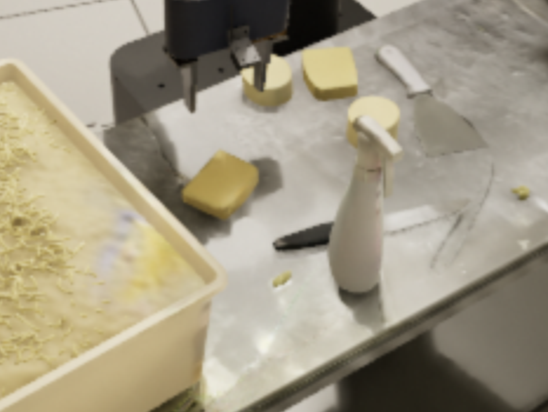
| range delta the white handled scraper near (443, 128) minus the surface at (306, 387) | 0.29 metres |
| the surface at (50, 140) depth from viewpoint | 1.30 metres |
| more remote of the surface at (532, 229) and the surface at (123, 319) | the surface at (532, 229) |
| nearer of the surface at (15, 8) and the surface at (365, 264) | the surface at (365, 264) |
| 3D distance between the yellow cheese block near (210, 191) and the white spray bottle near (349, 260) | 0.22 metres |
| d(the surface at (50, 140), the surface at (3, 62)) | 0.14 metres |
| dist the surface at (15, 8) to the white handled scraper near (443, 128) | 1.80 metres |
